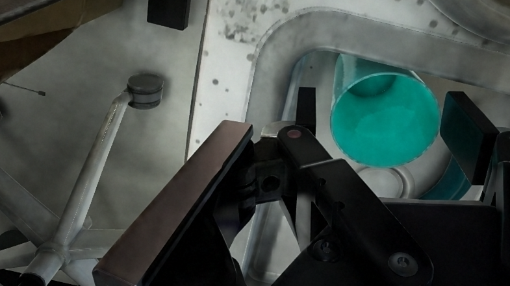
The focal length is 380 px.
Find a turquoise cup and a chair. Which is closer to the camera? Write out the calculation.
Turquoise cup: at (362, 126), depth ≈ 20.3 cm
Chair: at (34, 224), depth ≈ 72.1 cm
Depths: 20.3 < 72.1
Answer: turquoise cup
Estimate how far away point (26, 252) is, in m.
0.76
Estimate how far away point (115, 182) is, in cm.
88.8
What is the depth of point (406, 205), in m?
0.09
